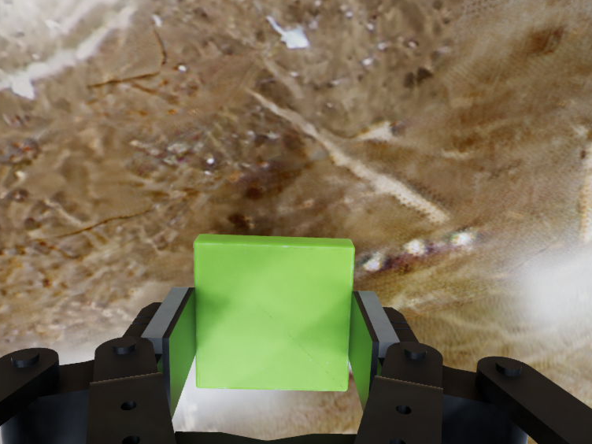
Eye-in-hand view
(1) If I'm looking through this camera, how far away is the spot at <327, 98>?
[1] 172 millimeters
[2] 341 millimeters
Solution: 1
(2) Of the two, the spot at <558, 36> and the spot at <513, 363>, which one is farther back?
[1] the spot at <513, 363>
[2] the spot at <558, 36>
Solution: 2
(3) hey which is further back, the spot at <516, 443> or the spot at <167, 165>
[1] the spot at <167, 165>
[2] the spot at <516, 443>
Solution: 1
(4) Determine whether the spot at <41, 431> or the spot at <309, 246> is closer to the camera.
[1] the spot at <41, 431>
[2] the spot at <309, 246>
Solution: 1
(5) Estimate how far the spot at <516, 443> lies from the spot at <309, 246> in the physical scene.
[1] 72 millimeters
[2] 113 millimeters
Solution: 1
